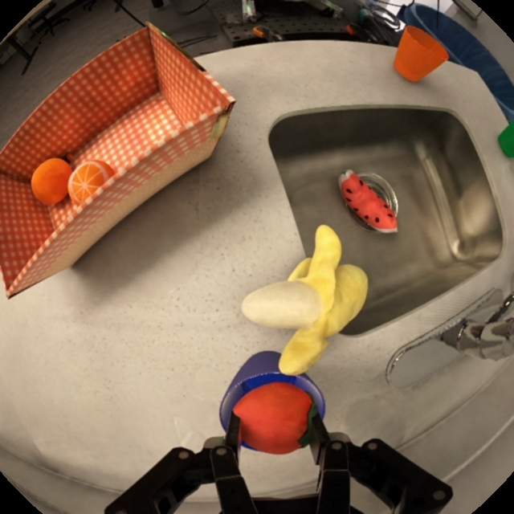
fingertip line-up move for the banana @ (320, 289) = 0.036 meters right, then 0.086 meters up
fingertip line-up move for the plush orange @ (59, 173) = 0.239 meters left, then 0.207 meters up
fingertip line-up move for the watermelon slice toy @ (381, 220) = 0.191 meters right, then 0.174 meters up
